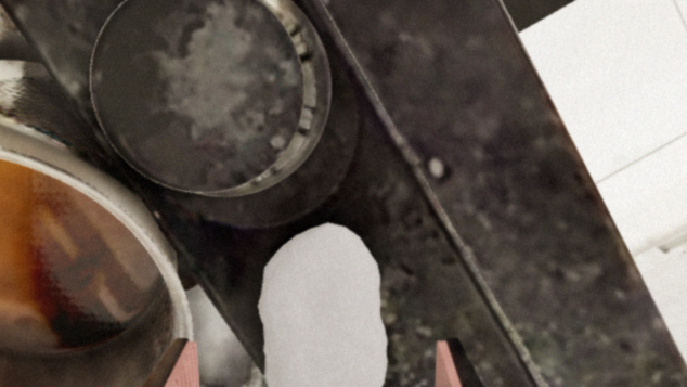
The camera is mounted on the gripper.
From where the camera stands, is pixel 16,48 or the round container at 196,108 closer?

The round container at 196,108

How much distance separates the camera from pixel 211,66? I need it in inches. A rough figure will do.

Roughly 8 in

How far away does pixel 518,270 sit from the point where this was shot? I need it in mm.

Roughly 213 mm

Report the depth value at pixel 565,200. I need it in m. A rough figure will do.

Roughly 0.21 m

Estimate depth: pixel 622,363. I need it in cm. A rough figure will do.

Roughly 22 cm

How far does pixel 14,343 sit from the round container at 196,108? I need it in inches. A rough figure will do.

Roughly 7 in

